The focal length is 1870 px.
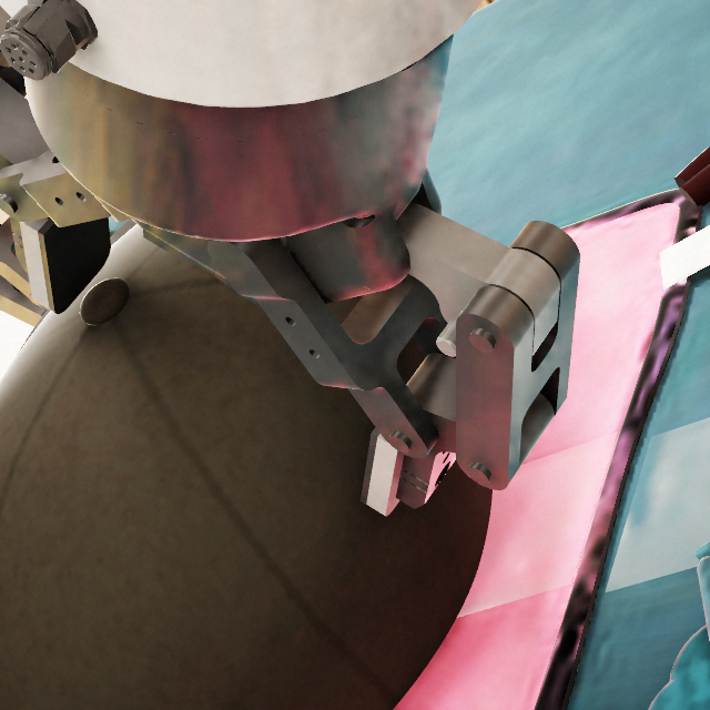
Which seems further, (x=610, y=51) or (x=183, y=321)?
(x=610, y=51)

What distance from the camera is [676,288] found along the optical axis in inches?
20.18

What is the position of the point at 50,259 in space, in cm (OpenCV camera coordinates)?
(-6.8, -2.2, 41.9)

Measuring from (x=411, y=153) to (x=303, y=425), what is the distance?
113mm

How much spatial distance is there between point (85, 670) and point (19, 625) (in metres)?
0.02

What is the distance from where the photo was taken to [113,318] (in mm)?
445

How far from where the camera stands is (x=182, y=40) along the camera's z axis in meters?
0.26

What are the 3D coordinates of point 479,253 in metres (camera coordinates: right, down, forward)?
(0.023, -0.018, 0.337)

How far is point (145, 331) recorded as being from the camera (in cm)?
43.8

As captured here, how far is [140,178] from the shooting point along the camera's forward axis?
305mm

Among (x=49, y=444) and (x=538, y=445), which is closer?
(x=49, y=444)

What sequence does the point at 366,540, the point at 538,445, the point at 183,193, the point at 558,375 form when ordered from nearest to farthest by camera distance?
the point at 183,193 < the point at 558,375 < the point at 366,540 < the point at 538,445

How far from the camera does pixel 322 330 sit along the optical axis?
357mm

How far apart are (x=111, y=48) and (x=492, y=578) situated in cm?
23.2

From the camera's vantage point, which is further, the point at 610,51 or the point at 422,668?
the point at 610,51

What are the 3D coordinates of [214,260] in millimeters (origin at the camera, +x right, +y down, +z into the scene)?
(-26, -18, 352)

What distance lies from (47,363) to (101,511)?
46mm

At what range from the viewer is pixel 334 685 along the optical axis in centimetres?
43.3

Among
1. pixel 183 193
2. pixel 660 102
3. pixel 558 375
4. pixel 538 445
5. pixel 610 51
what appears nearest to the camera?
pixel 183 193

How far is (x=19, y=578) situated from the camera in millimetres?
432

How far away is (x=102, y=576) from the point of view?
16.61 inches

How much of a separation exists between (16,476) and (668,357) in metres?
0.17

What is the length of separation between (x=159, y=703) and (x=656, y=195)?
0.23 meters
